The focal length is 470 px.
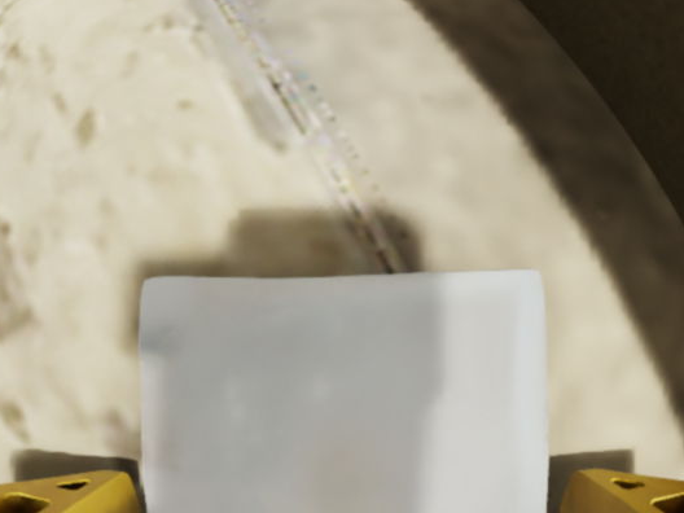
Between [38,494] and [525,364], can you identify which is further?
[525,364]

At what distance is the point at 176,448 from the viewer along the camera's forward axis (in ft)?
0.275

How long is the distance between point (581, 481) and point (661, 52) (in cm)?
10.3

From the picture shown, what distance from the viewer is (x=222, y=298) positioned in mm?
93

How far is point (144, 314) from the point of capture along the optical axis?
0.288ft

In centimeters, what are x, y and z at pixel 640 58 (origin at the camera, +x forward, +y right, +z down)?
(9.9, 7.8, -5.4)

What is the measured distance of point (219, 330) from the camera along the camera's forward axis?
0.092 metres

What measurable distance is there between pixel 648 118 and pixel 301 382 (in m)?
0.113

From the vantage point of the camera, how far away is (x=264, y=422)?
8.9 centimetres

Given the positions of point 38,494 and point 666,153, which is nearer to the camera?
point 38,494

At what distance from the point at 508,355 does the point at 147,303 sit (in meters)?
0.073

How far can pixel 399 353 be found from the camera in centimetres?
9.2

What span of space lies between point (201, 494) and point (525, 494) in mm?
65

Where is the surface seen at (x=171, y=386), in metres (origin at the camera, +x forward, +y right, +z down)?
(0.087, -0.034, 0.026)

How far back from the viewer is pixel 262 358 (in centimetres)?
9.2

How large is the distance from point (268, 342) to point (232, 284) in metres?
0.014

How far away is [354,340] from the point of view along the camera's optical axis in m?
0.094

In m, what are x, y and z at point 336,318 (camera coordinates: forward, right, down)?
(0.094, -0.001, 0.012)

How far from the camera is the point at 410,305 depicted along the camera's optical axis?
94 mm

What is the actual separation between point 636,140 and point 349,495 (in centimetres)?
12.1

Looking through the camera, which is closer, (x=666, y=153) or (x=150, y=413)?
(x=150, y=413)
